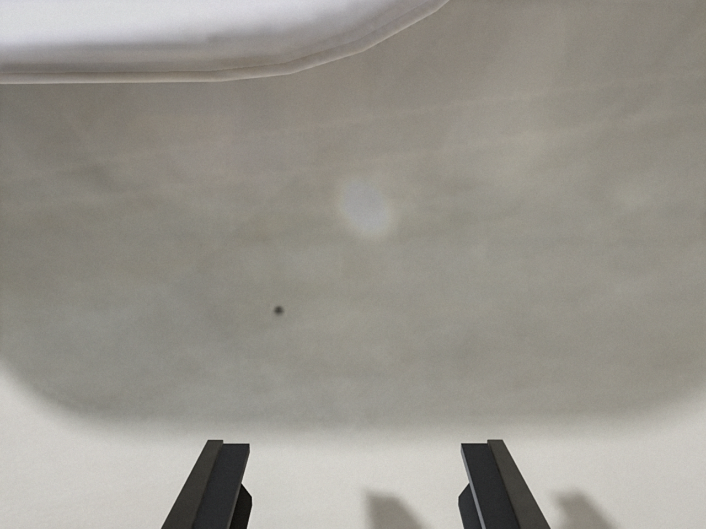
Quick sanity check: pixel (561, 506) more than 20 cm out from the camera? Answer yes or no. yes
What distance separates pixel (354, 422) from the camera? roughly 26.0 cm
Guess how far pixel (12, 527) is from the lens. roughly 28.3 cm
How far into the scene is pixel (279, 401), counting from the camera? roughly 25.6 cm
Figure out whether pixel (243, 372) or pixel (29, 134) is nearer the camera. pixel (29, 134)
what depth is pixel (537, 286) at roughly 23.6 cm
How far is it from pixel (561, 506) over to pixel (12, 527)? roughly 22.7 cm
